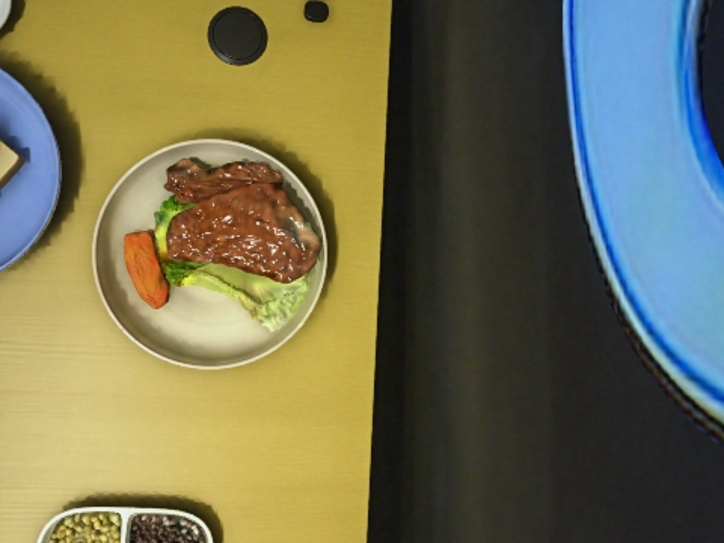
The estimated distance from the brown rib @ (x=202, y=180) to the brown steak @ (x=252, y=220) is 6.0 cm.
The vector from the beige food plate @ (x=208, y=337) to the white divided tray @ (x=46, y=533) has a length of 21.9 cm.
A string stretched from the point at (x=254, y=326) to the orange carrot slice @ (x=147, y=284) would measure 10.6 cm.
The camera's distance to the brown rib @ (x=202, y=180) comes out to 55.5 cm.
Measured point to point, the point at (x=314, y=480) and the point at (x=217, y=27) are 44.7 cm apart.
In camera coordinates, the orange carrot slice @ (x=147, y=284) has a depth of 55.2 cm.
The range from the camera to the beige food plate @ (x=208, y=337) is 57.1 cm.
